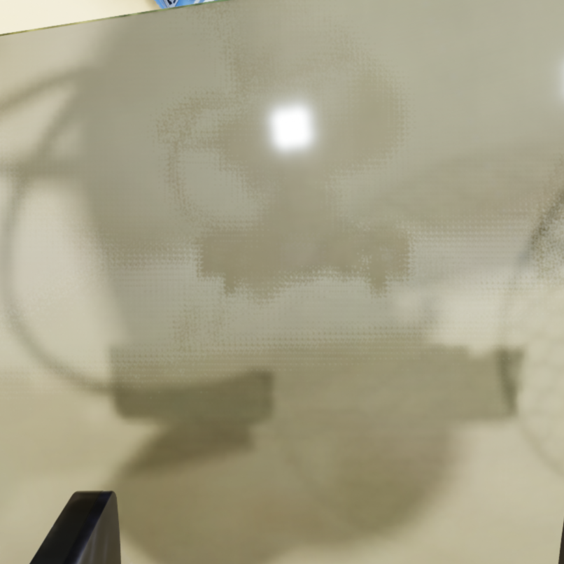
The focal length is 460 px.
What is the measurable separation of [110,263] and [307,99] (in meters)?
0.096

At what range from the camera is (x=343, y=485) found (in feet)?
0.665

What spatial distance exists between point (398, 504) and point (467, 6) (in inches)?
7.76

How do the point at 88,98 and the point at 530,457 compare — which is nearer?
the point at 88,98

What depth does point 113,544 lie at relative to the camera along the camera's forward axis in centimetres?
8.7

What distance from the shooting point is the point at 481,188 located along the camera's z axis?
0.553 ft

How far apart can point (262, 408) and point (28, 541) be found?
0.416 ft

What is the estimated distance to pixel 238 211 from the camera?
0.564 ft

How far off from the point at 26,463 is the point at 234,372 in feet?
0.332

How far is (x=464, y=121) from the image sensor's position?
0.162 m

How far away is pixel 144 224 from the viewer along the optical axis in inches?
6.83

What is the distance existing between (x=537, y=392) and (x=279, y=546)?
13.0 centimetres

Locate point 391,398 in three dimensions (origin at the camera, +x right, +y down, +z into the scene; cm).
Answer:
(4.5, 4.8, 19.1)

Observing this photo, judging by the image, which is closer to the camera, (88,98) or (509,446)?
(88,98)

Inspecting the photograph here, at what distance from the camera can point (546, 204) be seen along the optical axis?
0.557ft

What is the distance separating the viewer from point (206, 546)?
0.695 feet

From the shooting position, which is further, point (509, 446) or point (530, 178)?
point (509, 446)

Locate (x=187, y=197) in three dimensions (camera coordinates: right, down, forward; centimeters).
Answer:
(-3.5, -3.2, 17.1)

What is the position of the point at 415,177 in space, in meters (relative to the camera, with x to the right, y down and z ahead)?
(0.049, -0.038, 0.168)

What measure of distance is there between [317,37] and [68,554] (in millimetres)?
158

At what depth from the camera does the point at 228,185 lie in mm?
169
